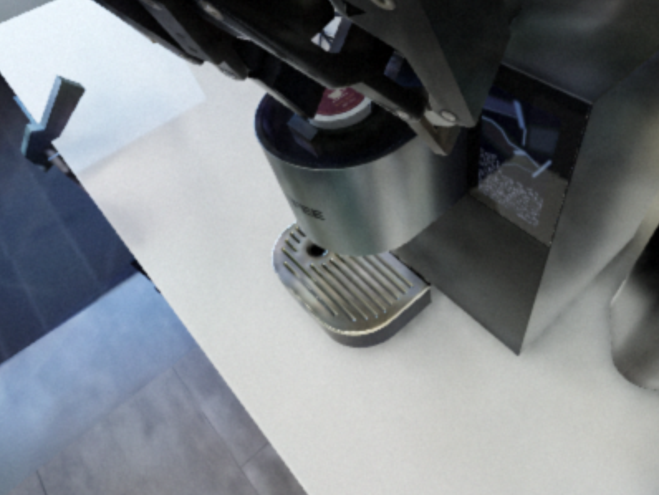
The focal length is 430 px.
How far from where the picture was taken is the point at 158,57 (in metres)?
1.035

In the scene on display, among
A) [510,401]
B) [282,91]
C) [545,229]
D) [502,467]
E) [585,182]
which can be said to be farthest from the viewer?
[510,401]

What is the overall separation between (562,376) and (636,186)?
211 millimetres

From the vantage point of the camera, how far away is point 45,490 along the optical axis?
144.4 centimetres

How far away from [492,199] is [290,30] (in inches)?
9.40

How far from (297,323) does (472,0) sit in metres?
0.487

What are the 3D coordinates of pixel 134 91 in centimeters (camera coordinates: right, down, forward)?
(-37.3, -30.7, 96.7)

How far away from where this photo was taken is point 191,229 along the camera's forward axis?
0.694 meters

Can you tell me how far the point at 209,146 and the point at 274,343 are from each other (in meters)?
0.414

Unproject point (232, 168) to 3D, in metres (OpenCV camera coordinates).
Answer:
(-0.150, -0.128, 0.757)

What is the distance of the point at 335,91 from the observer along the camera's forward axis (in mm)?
288

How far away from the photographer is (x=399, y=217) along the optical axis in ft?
0.989

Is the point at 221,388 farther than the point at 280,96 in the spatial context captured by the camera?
Yes

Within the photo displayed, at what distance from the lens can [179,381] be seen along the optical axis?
1545 millimetres

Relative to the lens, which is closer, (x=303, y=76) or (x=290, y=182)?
(x=303, y=76)

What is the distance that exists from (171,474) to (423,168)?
1404mm

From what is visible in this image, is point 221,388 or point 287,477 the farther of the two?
point 221,388

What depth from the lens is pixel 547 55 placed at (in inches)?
8.80

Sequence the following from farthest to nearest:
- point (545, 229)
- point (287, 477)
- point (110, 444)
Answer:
point (110, 444)
point (287, 477)
point (545, 229)

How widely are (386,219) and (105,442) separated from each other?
1.531m

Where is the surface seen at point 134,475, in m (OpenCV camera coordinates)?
(-0.565, 0.688, 1.393)

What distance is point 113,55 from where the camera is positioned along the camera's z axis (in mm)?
1080

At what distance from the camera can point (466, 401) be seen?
43.7 cm
